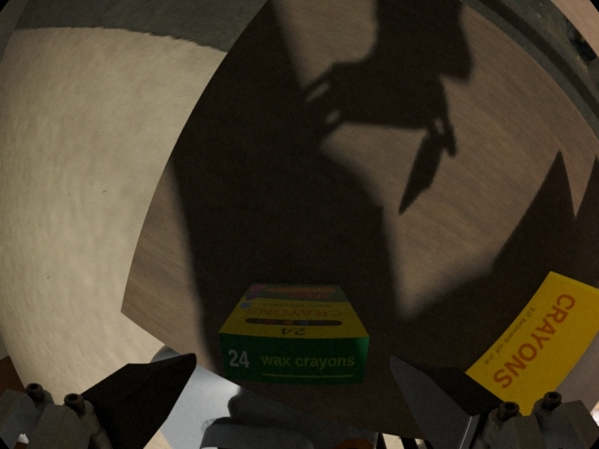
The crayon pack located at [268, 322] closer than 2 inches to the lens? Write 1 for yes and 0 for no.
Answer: 0
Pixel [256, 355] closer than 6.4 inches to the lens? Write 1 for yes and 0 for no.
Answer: 1
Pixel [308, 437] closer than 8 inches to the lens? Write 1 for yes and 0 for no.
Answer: 0
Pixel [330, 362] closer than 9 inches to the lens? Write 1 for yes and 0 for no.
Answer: 1
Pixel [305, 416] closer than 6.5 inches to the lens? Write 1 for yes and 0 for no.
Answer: 0
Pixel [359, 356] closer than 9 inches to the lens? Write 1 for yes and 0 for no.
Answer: 1
